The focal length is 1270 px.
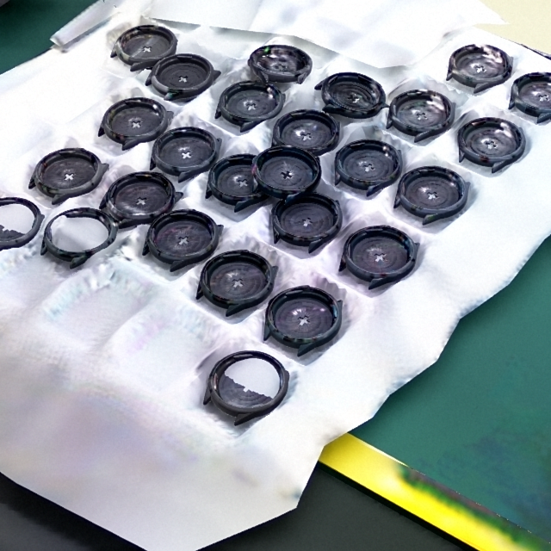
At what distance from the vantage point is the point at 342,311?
777mm

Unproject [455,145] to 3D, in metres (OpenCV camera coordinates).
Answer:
(0.124, -0.090, 0.875)

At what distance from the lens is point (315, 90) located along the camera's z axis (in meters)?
0.914

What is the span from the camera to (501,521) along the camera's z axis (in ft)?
2.221

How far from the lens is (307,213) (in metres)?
0.834

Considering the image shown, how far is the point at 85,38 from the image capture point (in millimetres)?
964

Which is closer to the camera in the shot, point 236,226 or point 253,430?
point 253,430

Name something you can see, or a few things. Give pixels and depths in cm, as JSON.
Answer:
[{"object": "black component", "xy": [298, 62], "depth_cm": 94.0}]

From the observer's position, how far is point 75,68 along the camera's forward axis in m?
0.940

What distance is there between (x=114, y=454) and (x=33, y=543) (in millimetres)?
64

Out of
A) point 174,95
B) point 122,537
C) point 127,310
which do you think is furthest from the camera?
point 174,95

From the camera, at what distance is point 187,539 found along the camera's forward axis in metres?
0.662

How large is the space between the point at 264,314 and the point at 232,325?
2.2 cm

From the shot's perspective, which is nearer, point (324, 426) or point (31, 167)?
point (324, 426)

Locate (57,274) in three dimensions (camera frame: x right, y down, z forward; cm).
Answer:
(-13.8, -0.1, 80.3)

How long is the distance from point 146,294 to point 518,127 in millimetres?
286

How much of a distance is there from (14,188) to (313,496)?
310 mm

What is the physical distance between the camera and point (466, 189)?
834 mm
